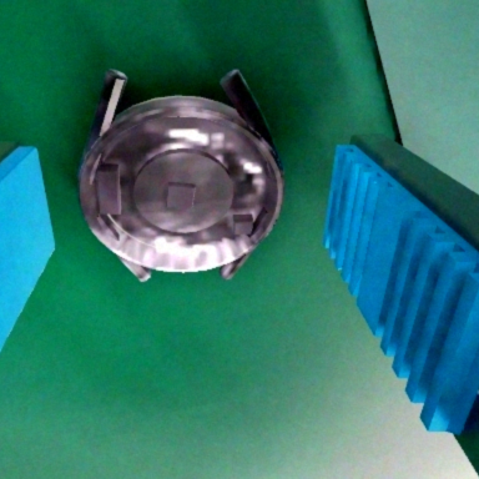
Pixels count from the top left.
Tell me which way, left or right, the TCP should go for pixel column 331, row 383. Reply in plain English.
=> My answer: right.
How far forward along the tool axis does pixel column 376, row 115 sit relative to the gripper's fingertips? Reply in plain English.
=> Still 1.1 cm.
Need to align with pixel column 125, row 393: what's my horizontal and vertical correction? Reply in plain English.
=> Move 2.3 cm to the left and 9.6 cm down.
Determine if pixel column 376, row 115 is positioned left of the end effector. Yes or no?
=> no
How far is pixel column 331, row 383 from me, looking through this camera? Reply in plain English.
=> That's 16.2 cm.
